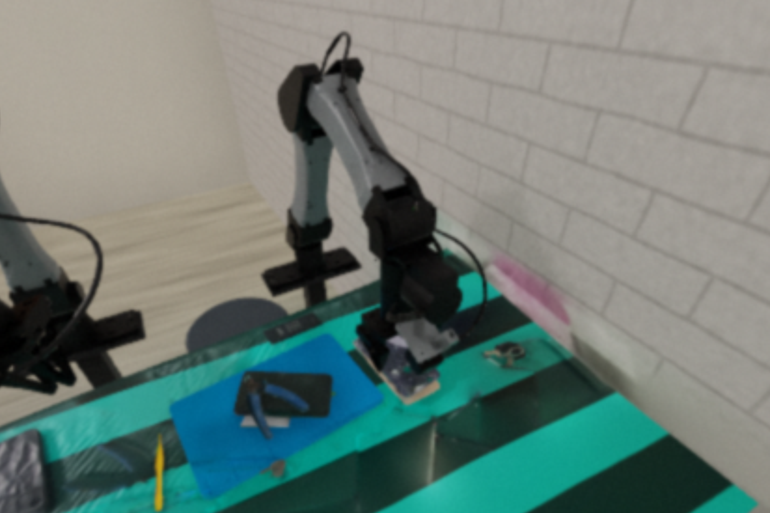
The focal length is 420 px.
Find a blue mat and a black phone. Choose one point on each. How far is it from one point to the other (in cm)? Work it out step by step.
Blue mat: at (224, 461), depth ≈ 58.2 cm
Black phone: at (310, 388), depth ≈ 63.9 cm
Difference across the image ≈ 14.4 cm
Depth difference = 63.9 - 58.2 = 5.7 cm
Straight-line distance = √(difference across the image² + depth difference²) = √(14.4² + 5.7²) = 15.5 cm
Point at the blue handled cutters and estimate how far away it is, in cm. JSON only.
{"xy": [254, 411], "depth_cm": 61.5}
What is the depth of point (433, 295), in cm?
49.8
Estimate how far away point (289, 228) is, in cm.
82.4
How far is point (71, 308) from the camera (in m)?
0.685
